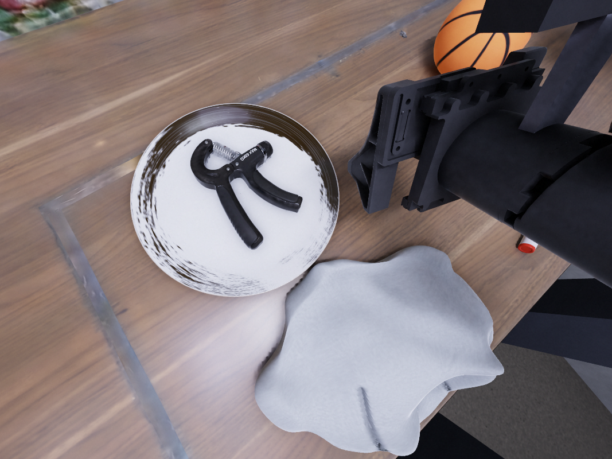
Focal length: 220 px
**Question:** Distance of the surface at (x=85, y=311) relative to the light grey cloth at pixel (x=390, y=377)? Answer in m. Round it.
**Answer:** 0.32 m

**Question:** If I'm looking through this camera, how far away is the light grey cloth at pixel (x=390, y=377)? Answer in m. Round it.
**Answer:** 0.20 m

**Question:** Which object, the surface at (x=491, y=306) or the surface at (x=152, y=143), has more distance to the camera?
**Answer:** The surface at (x=491, y=306)

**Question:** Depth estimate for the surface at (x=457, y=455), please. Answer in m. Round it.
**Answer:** 0.45 m

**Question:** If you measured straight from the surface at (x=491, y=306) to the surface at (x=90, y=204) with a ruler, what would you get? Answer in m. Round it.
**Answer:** 0.53 m

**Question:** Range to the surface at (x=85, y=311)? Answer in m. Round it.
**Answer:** 0.22 m

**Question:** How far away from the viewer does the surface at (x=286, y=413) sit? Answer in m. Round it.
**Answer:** 0.20 m

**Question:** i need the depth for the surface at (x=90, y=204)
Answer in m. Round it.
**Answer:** 0.24 m

